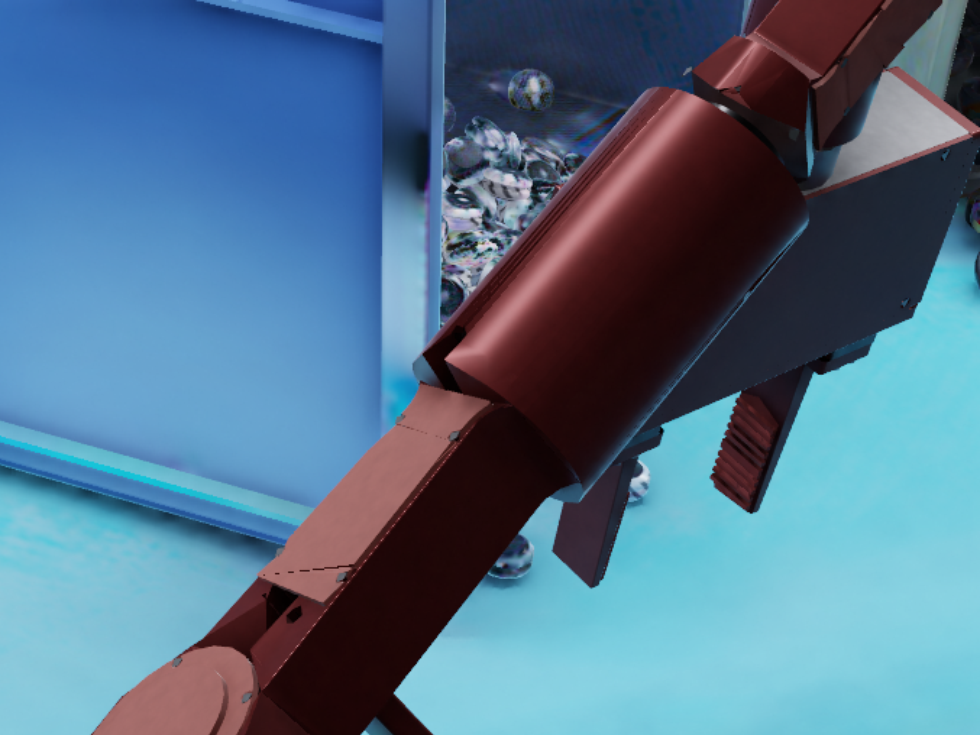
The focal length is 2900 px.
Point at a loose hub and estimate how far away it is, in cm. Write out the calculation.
Pixel: (495, 184)
Edges: (486, 178), (526, 188)
Size in pixels = √((526 − 486)² + (188 − 178)²) = 41 px
True size ≈ 1.9 cm
Distance = focal length × true size / size in pixels = 2900 × 1.9 / 41 = 134.4 cm
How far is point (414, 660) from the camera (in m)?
0.766
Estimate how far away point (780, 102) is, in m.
0.797
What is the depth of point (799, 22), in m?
0.815
